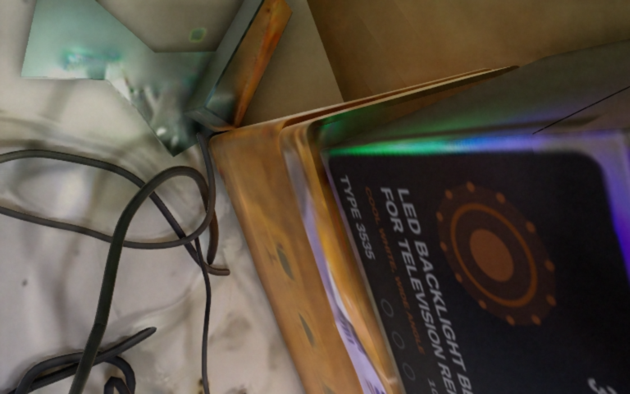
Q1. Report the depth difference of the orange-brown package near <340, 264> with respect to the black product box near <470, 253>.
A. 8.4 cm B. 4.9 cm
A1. B

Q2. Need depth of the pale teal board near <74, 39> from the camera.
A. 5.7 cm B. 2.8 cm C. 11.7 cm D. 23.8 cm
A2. D

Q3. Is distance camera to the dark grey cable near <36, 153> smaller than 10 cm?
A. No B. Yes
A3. A

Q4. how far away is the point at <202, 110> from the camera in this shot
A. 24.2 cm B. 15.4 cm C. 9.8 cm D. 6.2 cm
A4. A

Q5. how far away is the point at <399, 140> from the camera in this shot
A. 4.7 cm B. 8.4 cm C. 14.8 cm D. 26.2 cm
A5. C

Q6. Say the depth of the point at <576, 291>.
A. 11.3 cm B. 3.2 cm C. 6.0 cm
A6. A

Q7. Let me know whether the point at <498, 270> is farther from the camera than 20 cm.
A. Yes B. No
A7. B

